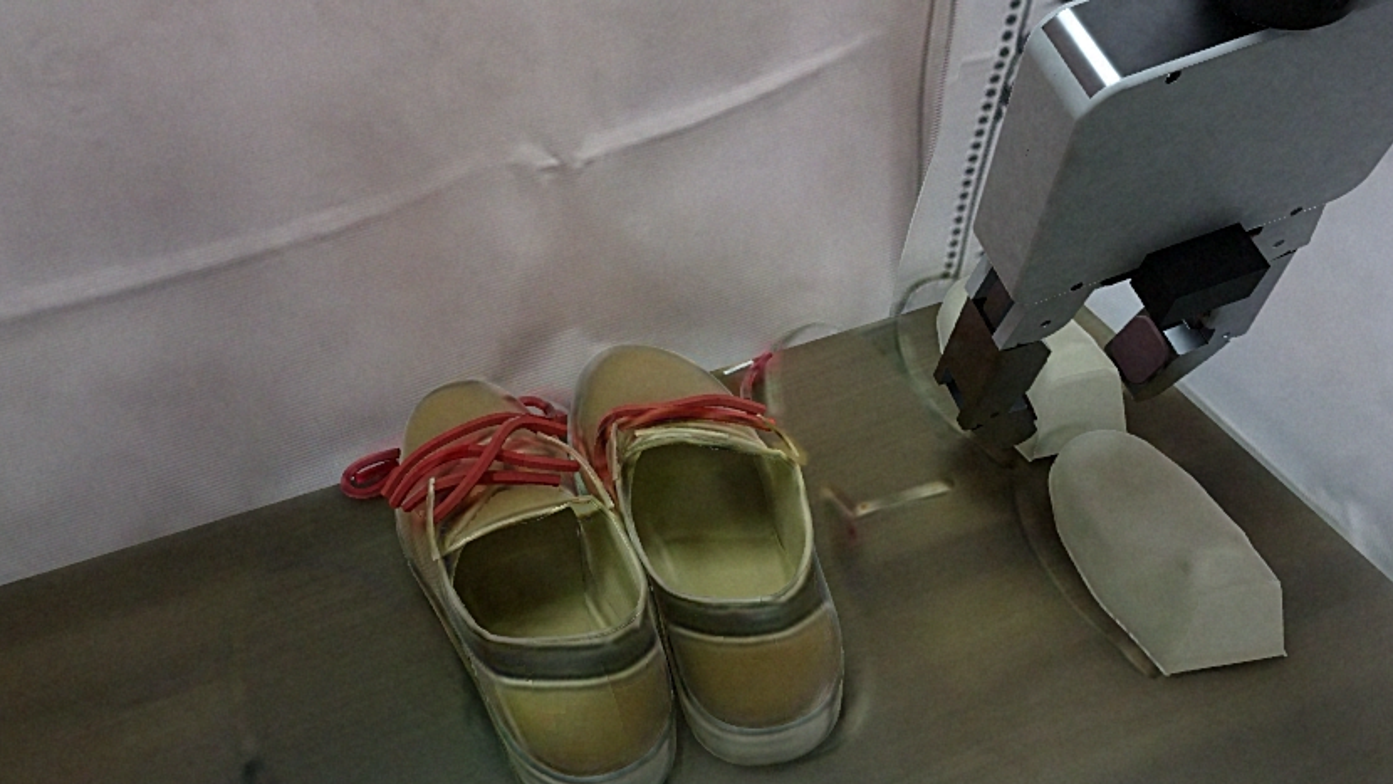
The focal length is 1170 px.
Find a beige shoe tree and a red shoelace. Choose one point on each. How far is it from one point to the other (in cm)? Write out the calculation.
Beige shoe tree: pixel (1177, 533), depth ~ 54.0 cm
Red shoelace: pixel (546, 423), depth ~ 55.6 cm
Gap in the image plane ~ 29.6 cm
Depth gap = 55.6 - 54.0 = 1.6 cm
Total distance = sqrt(gap in the image plane**2 + depth gap**2) = sqrt(29.6**2 + 1.6**2) = 29.6 cm
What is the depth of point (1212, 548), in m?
0.53
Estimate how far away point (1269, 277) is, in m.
0.54
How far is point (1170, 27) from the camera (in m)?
0.38
